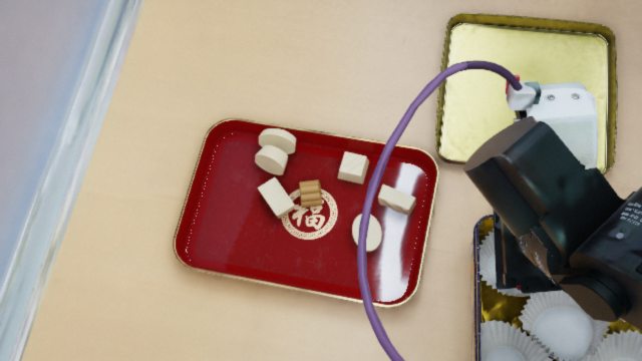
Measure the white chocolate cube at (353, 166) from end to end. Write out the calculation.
Actual size ~ 2.8 cm
Endpoints: (350, 181), (357, 154)
Size in pixels = sqrt((357 - 350)**2 + (181 - 154)**2) = 28 px
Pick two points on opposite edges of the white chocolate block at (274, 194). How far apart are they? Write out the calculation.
Actual size ~ 3.8 cm
Endpoints: (266, 182), (287, 213)
Size in pixels = sqrt((287 - 266)**2 + (213 - 182)**2) = 37 px
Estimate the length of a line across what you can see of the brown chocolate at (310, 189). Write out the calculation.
Actual size ~ 2.5 cm
Endpoints: (309, 180), (312, 206)
Size in pixels = sqrt((312 - 309)**2 + (206 - 180)**2) = 26 px
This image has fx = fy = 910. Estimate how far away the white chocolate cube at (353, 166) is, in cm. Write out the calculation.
Distance from the camera = focal length * actual size / size in pixels = 910 * 2.8 / 28 = 91.0 cm
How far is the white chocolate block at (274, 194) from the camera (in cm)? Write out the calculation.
Distance from the camera = focal length * actual size / size in pixels = 910 * 3.8 / 37 = 93.5 cm
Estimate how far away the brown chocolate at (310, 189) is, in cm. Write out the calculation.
Distance from the camera = focal length * actual size / size in pixels = 910 * 2.5 / 26 = 87.5 cm
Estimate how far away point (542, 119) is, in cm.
68.1
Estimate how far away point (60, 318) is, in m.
0.878
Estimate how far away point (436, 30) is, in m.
0.984
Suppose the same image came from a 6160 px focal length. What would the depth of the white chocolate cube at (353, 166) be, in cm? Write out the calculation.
Distance from the camera = focal length * actual size / size in pixels = 6160 * 2.8 / 28 = 616.0 cm
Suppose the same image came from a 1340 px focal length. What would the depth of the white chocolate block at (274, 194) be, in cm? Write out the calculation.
Distance from the camera = focal length * actual size / size in pixels = 1340 * 3.8 / 37 = 137.6 cm
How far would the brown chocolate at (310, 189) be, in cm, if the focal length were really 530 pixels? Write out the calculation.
Distance from the camera = focal length * actual size / size in pixels = 530 * 2.5 / 26 = 51.0 cm
